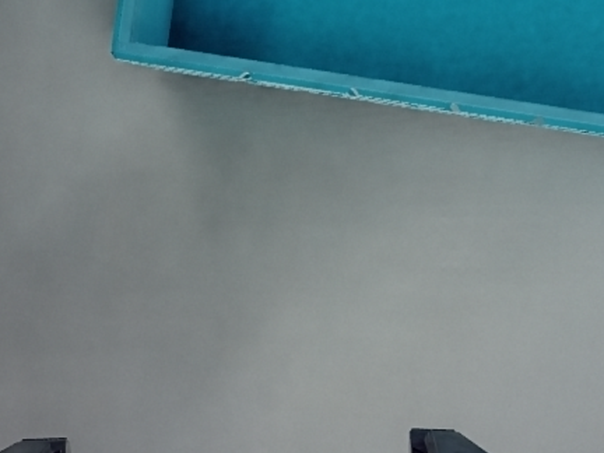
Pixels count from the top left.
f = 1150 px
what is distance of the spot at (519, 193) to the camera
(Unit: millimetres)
about 149 mm
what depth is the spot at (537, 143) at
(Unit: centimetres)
about 14.9 cm
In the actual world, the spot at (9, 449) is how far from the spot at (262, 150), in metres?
about 0.071 m
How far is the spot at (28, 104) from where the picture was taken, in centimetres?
about 14.8 cm
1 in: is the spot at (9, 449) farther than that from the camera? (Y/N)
Y
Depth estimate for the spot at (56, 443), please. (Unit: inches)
about 3.4 in
